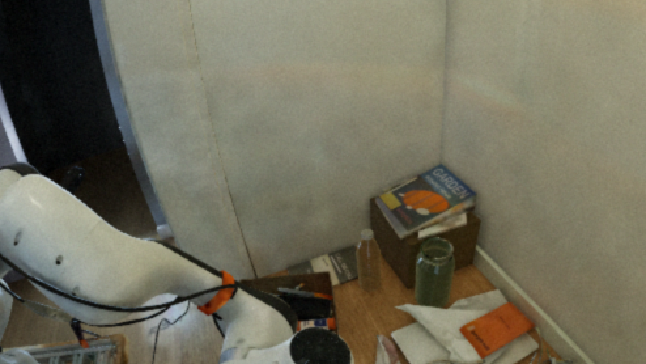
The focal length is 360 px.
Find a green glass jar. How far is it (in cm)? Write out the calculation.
Position in the image: (429, 279)
Opposite edges: (415, 271), (453, 273)
Span in pixels = sqrt((453 - 415)**2 + (273 - 271)**2) = 38 px
Real span ~ 8.7 cm
Depth = focal length * real span / span in pixels = 360 * 8.7 / 38 = 82.4 cm
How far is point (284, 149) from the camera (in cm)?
82.2
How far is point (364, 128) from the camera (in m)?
0.89
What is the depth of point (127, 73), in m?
0.56
